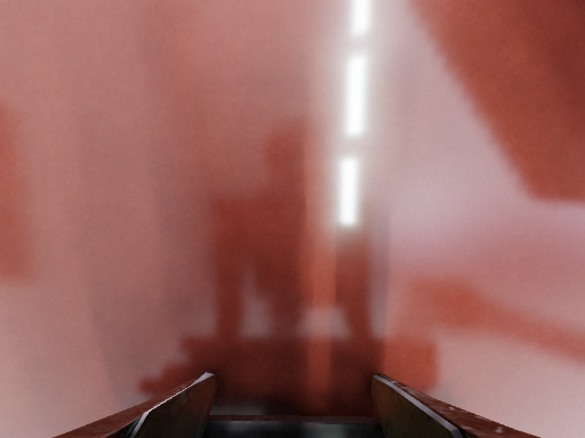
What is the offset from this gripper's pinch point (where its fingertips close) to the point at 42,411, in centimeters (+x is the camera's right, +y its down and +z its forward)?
(-13.3, 2.7, 0.8)

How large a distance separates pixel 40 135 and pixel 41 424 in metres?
0.153

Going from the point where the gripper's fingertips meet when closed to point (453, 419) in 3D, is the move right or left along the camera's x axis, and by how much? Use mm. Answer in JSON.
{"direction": "right", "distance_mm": 44}

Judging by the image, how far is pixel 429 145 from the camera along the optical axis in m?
0.087

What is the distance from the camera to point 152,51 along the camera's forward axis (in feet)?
0.262

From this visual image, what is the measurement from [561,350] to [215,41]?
0.703 ft

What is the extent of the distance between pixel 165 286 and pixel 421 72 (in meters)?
0.143

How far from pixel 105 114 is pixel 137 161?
0.82 inches

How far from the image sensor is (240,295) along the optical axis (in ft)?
0.326

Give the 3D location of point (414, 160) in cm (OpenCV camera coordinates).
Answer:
(5.1, -2.5, 8.8)

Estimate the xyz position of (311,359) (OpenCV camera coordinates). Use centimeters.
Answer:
(1.0, 7.2, 10.6)

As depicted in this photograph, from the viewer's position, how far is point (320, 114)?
0.276 ft

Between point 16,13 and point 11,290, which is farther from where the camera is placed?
point 11,290

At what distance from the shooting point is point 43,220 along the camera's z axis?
92mm

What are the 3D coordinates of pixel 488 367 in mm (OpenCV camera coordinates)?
(101, 77, 107)

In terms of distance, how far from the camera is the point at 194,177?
0.292 ft

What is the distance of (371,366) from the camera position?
4.21 inches

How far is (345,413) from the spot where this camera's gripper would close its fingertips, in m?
0.042

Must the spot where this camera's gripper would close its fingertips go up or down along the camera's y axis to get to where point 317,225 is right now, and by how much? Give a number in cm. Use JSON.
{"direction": "up", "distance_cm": 7.3}

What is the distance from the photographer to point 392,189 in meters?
0.090

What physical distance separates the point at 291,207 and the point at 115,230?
0.260 ft

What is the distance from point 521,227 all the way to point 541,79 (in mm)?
60

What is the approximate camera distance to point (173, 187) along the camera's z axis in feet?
0.294
